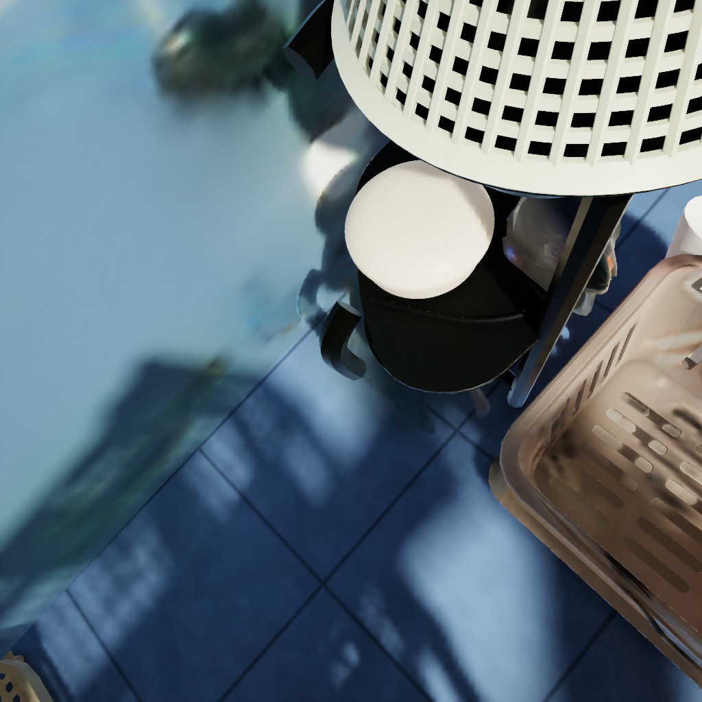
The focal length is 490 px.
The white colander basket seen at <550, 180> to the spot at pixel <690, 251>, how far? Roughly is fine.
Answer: 0.29 m
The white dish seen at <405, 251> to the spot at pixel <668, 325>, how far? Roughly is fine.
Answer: 0.26 m
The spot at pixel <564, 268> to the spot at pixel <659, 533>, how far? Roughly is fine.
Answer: 0.33 m
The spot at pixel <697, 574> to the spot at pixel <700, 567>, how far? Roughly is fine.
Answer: 0.03 m
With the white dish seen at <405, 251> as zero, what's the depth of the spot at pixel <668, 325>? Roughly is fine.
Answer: 0.10 m
